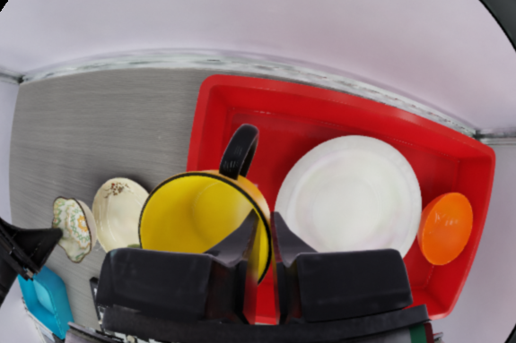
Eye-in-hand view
the orange bowl at (451, 234) L/R of the gripper = right
the patterned bowl at (75, 231) left or right of hand = left
jaw tips to the orange bowl at (451, 234) forward along the gripper's axis = 4.0 centimeters
